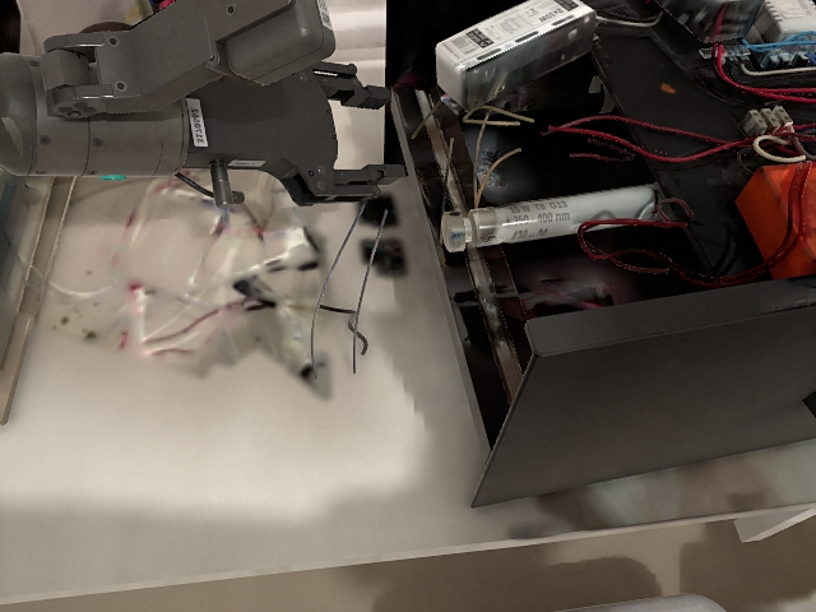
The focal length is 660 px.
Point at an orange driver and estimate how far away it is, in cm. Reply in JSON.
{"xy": [769, 188], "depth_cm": 36.1}
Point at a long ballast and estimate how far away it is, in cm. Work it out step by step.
Location: (532, 51)
Opposite edges: (437, 83), (595, 10)
Size in the image = sqrt((595 - 437)^2 + (83 - 10)^2) = 174 px
Physical size: about 11.3 cm
Distance from the camera = focal length * physical size / size in the image = 660 * 11.3 / 174 = 42.9 cm
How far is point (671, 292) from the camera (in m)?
0.484
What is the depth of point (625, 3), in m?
0.501
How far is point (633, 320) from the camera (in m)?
0.301
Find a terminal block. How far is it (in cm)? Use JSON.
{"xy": [760, 123], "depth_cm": 41.7}
